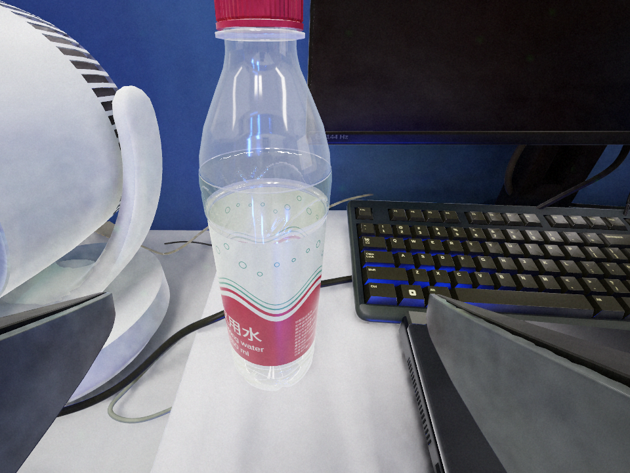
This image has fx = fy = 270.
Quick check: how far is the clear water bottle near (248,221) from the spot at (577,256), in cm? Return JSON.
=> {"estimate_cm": 33.7}
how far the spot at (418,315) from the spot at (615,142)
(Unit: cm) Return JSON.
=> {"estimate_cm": 24.1}
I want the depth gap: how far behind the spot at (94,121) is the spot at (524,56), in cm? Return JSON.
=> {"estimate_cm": 4.4}
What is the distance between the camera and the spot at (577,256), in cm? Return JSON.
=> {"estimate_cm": 29.6}
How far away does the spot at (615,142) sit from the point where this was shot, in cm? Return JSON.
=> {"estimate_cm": 27.5}
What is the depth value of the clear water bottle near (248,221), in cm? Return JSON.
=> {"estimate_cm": 11.2}
